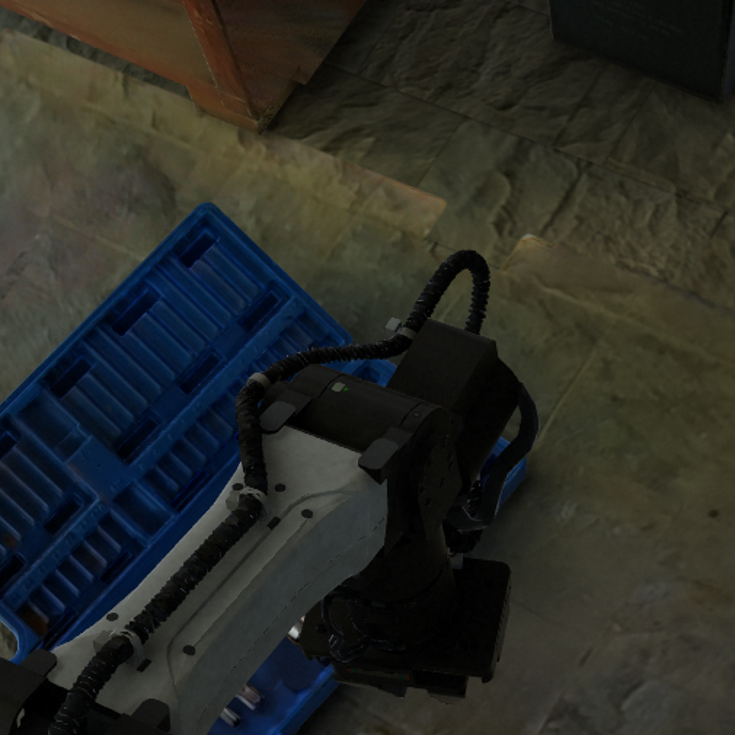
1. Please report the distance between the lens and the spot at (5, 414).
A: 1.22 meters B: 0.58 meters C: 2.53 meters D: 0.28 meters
A
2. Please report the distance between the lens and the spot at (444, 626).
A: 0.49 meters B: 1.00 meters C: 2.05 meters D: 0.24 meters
B
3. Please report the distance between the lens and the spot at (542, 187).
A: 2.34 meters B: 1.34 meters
B
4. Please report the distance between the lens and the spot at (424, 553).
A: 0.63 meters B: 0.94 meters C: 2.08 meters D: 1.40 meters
B
